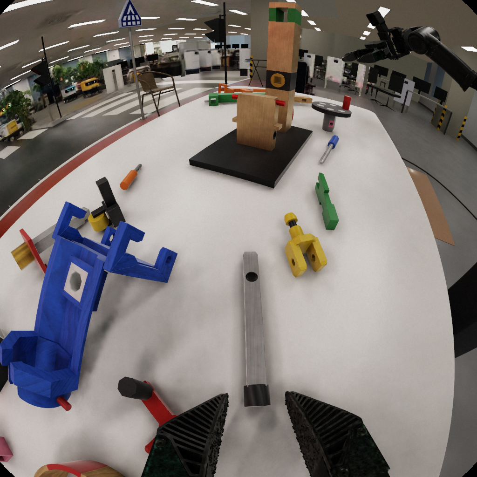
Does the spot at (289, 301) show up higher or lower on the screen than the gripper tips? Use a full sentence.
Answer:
In the shot, the spot at (289, 301) appears higher than the gripper tips.
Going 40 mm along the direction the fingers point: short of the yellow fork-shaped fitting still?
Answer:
Yes.
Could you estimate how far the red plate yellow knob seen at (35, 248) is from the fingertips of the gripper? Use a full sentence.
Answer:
The straight-line distance between the gripper tips and the red plate yellow knob seen at (35, 248) is 232 mm.
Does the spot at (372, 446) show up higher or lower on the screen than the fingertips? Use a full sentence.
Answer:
The spot at (372, 446) is lower in the image.
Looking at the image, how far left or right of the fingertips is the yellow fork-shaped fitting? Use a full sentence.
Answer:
Seen from the wrist camera, the yellow fork-shaped fitting is offset from the fingertips by 39 mm right.
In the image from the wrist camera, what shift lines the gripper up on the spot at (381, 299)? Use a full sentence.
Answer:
Getting the TCP in line with the spot at (381, 299) takes 117 mm right and 42 mm up.
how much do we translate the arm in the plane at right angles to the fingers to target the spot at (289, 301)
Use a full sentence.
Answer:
Aligning the claw with the spot at (289, 301) in the gripper's frame takes 30 mm right and 47 mm up.
